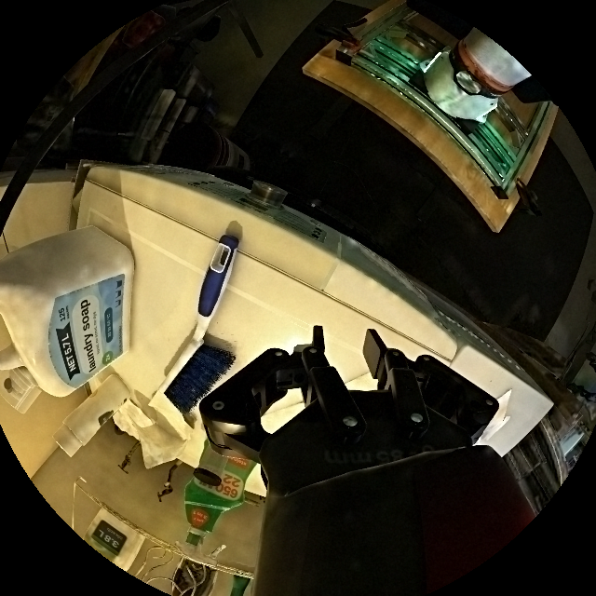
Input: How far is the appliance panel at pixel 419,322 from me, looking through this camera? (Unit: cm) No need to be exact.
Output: 24 cm
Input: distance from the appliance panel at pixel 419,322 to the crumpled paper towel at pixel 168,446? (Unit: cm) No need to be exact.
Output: 54 cm
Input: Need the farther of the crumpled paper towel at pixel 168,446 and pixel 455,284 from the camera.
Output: pixel 455,284
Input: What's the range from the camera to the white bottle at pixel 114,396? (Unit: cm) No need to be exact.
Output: 34 cm
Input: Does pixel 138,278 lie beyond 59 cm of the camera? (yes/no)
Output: no
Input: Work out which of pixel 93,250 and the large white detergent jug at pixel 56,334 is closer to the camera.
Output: the large white detergent jug at pixel 56,334
